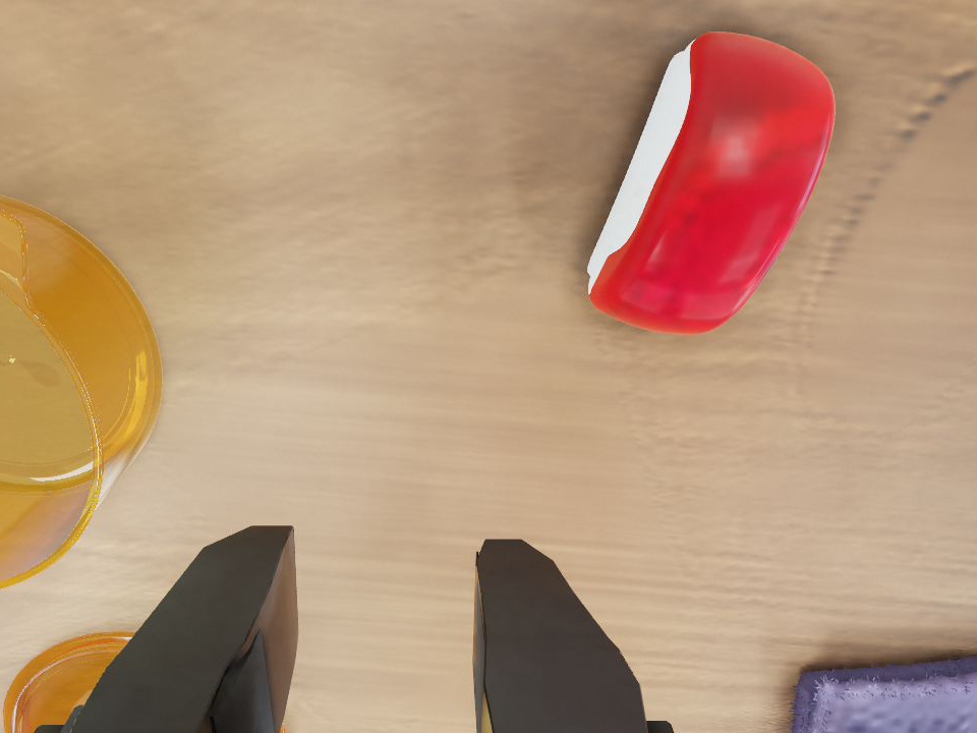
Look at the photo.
1. Left or right: which way must the jaws travel to line up with the point at (x=68, y=631)? Format: JSON
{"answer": "left"}
2. What lateral offset do the fingertips have to make up to be aligned with the point at (x=891, y=242) (cm)? Format: JSON Count right as positive.
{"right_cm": 11.3}
3. If the hand keeps moving straight where it points, how far until the fingertips are level with the point at (x=68, y=631) (cm)? Format: JSON
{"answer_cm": 6.3}
4. For alignment with the point at (x=479, y=485), what lateral step should the arm take (cm)? Format: JSON Use signs: + is right.
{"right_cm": 2.1}
5. in gripper frame, up/down to the point at (x=891, y=242) (cm)? Format: JSON Use signs: + is up.
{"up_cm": 4.2}
